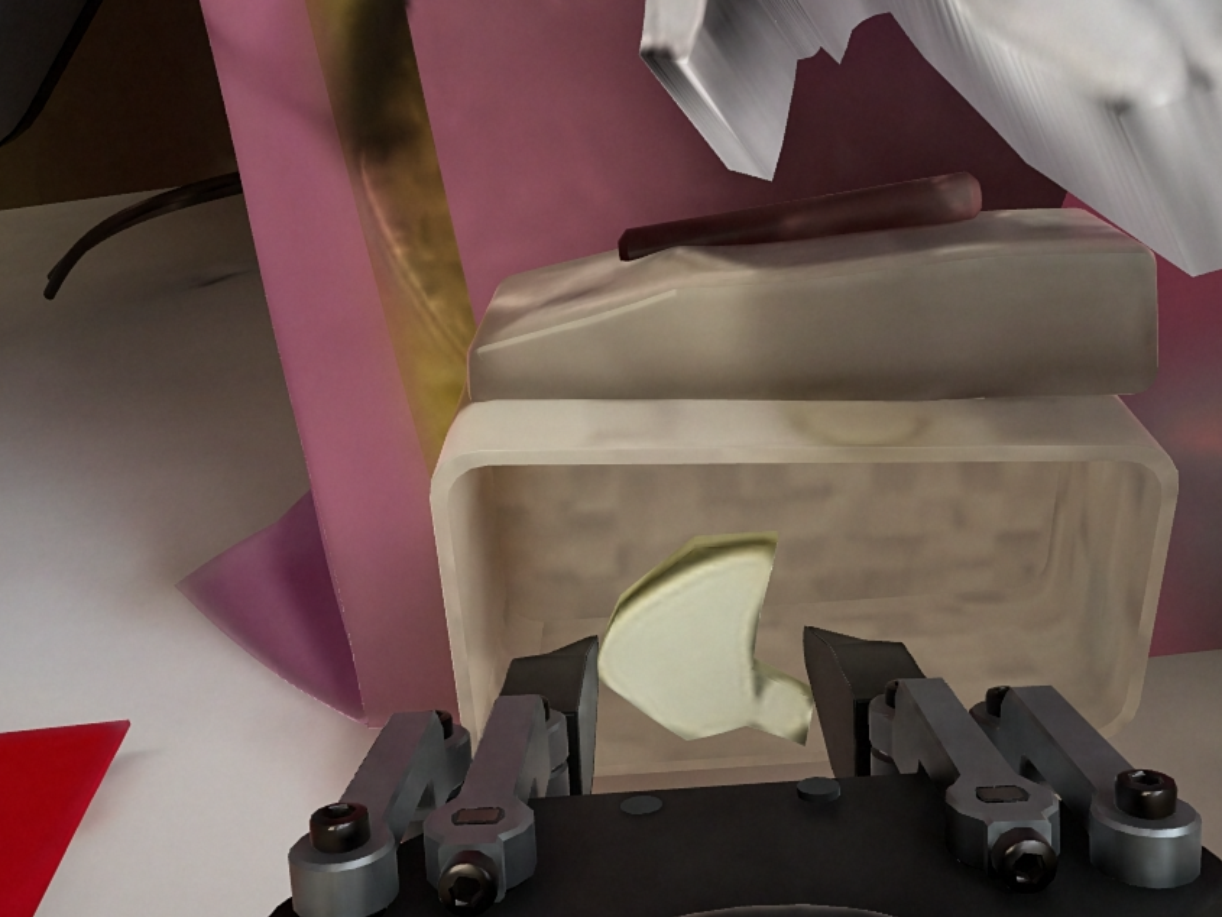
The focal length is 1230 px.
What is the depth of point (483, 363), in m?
0.233
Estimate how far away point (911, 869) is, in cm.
12.0
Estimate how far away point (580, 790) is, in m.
0.176
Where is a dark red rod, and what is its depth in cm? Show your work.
Pixel: (775, 219)
Opposite edges: (620, 238), (981, 193)
Size in the image = sqrt((981 - 620)^2 + (238 - 193)^2) = 364 px
Physical size: about 7.3 cm
Depth = focal length * physical size / size in the image = 1230 * 7.3 / 364 = 24.7 cm
